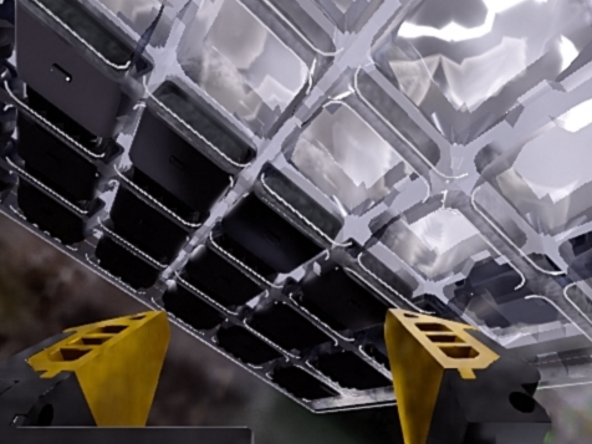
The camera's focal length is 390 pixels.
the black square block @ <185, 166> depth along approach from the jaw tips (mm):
46
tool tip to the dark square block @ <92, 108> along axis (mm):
53
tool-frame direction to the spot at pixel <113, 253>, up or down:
down
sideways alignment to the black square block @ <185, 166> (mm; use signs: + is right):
-44
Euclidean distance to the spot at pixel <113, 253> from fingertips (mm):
166
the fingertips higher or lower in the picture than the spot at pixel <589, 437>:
higher
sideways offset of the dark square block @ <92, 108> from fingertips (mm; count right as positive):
-84
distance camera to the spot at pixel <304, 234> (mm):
187
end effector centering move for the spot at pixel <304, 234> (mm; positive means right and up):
+11, +25
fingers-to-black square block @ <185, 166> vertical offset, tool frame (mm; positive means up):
+56
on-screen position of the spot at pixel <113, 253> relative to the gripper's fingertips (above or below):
above
